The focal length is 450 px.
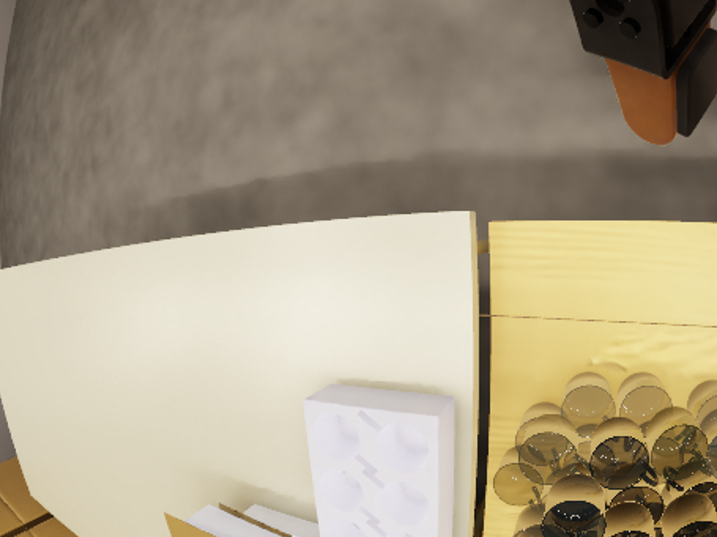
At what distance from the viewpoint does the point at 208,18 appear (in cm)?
158.0

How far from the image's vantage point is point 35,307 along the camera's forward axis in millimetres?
897

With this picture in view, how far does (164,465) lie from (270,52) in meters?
1.352

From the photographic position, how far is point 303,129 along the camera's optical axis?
1.409 metres

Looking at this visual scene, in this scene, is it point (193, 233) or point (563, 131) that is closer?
point (563, 131)

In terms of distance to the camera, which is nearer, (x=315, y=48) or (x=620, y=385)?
(x=620, y=385)

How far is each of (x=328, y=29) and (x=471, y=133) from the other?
61.3 centimetres

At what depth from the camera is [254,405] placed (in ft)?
1.851

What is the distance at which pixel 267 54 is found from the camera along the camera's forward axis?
1.456 metres

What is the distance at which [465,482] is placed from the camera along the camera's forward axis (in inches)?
17.13

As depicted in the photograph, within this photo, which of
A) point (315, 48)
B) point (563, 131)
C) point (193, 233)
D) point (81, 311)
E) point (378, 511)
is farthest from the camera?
point (193, 233)

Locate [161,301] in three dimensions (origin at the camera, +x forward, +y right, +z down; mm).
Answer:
(635, -302, 45)

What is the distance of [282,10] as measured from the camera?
1.412 m

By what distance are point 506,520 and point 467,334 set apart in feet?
0.825

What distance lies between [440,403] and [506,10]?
1.145 m

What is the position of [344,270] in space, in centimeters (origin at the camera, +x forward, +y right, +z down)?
(48.2, -1.5, 0.2)

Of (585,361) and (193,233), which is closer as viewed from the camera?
(585,361)

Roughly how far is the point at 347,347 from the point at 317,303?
0.061 metres

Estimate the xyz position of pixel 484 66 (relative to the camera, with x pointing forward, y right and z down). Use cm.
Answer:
(112.5, 34.3, -57.0)

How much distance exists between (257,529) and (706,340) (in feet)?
1.903

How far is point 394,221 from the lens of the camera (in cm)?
45.0

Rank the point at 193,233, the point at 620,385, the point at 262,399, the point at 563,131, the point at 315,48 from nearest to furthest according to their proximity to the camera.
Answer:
1. the point at 620,385
2. the point at 262,399
3. the point at 563,131
4. the point at 315,48
5. the point at 193,233

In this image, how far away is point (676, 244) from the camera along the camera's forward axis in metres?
0.357
